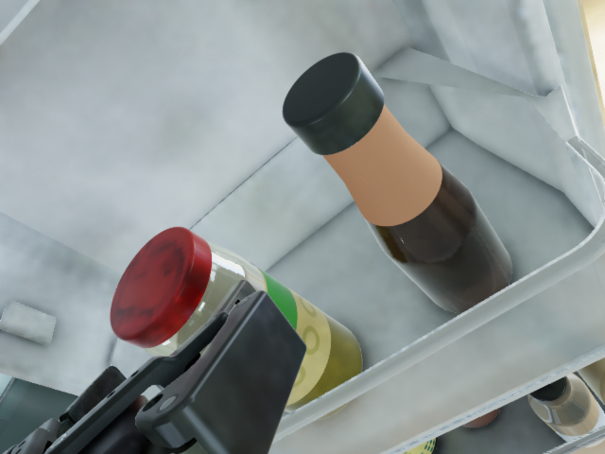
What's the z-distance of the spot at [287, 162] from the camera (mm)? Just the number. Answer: 347
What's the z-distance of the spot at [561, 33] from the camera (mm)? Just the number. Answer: 249
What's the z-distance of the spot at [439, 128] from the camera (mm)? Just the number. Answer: 363
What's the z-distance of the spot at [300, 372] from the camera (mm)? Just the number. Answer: 251
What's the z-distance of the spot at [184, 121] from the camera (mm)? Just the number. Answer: 306
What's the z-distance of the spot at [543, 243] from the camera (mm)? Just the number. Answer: 269
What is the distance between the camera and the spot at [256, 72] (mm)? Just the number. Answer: 298
